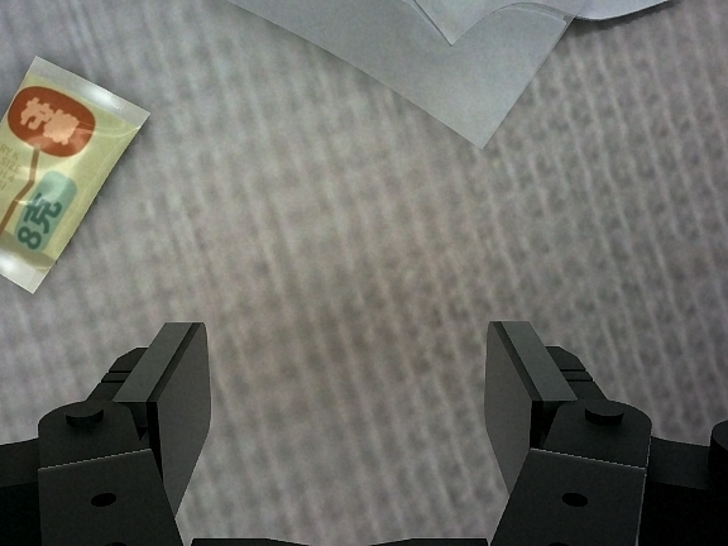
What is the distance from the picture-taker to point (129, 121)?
10.00 inches

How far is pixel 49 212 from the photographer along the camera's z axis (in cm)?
24.8

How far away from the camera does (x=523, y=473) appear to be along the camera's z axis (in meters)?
0.09

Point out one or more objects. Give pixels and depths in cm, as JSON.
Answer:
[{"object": "yellow candy packet", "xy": [32, 186], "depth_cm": 24.7}]

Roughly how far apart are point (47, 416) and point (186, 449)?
0.03 m

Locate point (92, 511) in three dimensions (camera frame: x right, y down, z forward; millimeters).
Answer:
(-26, 23, 80)

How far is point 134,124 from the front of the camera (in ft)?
0.83

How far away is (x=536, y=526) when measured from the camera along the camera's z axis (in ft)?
0.26

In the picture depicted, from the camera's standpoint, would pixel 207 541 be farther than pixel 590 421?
No

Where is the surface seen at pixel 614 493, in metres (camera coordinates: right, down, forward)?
(0.025, 0.022, 0.083)

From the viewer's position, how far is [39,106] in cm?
24.7

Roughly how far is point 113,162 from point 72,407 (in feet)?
0.52

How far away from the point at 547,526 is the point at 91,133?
20.7 cm

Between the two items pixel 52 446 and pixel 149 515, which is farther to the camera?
pixel 52 446

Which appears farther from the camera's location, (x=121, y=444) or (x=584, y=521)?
(x=121, y=444)

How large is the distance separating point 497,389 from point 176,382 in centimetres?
5.5

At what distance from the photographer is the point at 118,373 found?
13.7 cm

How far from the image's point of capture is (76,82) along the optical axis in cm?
25.3
